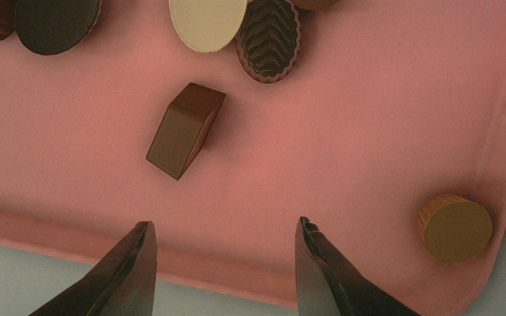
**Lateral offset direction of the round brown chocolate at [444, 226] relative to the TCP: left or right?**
Right.

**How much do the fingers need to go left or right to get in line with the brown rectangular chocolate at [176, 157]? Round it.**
Left by 2 cm.

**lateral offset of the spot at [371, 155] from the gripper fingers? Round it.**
Right by 6 cm.

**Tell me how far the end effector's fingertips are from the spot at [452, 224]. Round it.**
10 cm.

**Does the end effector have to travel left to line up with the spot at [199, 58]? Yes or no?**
Yes.

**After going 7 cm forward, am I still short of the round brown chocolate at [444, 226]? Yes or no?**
No.

